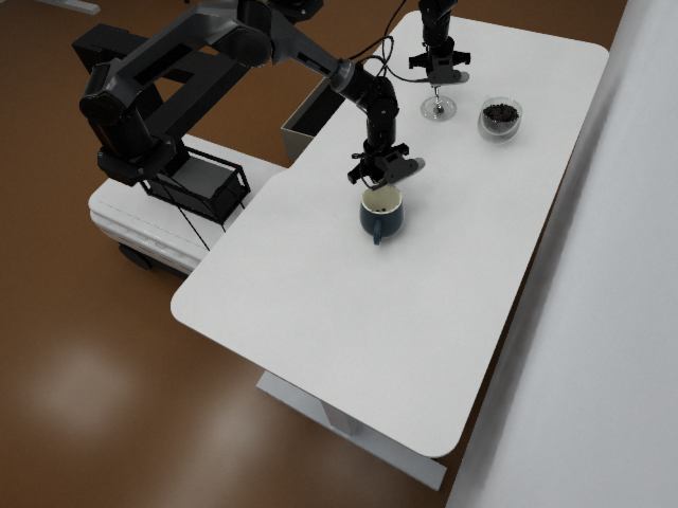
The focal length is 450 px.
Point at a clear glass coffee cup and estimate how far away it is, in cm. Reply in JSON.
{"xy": [500, 132], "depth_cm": 100.9}
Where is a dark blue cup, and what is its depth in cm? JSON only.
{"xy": [385, 222], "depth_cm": 88.2}
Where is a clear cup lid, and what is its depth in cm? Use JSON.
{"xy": [427, 111], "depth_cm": 111.7}
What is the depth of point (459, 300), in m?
0.843
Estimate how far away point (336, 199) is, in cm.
100.8
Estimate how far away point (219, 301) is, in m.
0.887
